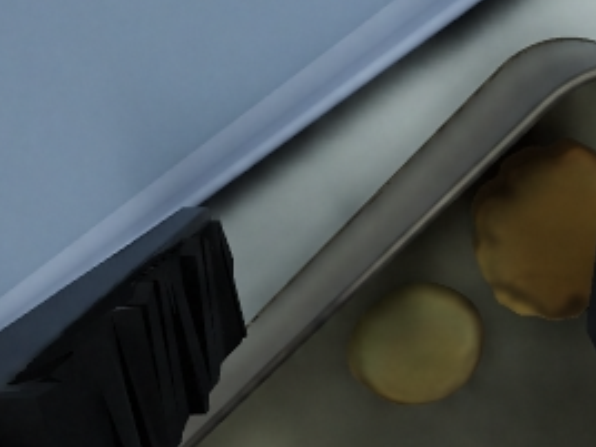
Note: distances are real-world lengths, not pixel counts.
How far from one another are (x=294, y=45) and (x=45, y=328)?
0.107 meters

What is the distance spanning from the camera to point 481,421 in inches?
6.80

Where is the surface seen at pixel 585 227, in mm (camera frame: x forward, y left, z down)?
(134, -71, 1)

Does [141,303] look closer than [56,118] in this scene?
Yes

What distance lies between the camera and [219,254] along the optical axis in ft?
0.278

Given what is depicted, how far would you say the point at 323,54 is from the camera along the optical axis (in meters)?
0.147

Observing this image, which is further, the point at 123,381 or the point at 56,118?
the point at 56,118

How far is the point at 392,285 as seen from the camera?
6.46 inches

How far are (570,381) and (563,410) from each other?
11 mm

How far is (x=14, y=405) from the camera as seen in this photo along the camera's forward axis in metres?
0.046

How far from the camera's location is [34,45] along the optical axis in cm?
16.2

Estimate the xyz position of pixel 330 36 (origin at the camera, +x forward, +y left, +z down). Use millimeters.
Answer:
(146, -9, -43)

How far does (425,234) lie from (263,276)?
0.050 m

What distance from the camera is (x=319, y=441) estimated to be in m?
0.187

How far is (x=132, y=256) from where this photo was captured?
0.238 ft
